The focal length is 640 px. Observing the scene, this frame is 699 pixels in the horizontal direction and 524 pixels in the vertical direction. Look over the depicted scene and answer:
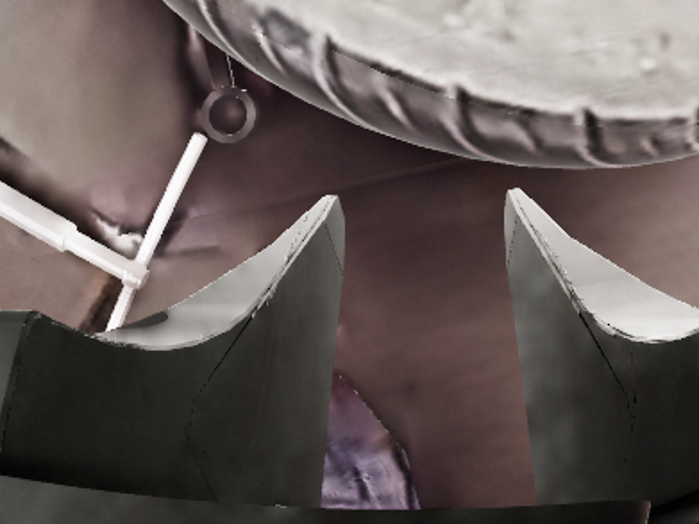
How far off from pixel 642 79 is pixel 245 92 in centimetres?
17.2

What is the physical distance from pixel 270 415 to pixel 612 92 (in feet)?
0.450

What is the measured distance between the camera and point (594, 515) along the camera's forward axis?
29 millimetres

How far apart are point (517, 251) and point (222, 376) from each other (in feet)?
0.240

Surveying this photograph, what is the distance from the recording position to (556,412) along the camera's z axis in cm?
9.7

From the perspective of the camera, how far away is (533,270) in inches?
4.35

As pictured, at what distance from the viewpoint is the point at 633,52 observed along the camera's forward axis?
168 millimetres

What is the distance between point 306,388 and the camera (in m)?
0.117

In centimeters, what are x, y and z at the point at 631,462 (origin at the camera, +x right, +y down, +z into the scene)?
(2.8, 2.1, 5.9)

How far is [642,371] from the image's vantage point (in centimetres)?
5.5

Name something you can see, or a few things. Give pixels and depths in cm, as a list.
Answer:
- ring spanner (226,88): 27.7 cm

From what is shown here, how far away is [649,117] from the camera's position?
0.178 m

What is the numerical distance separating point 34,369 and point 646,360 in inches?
1.99

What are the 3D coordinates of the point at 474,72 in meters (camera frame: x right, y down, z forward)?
(0.034, -0.053, 0.170)

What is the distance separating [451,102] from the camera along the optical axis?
180mm
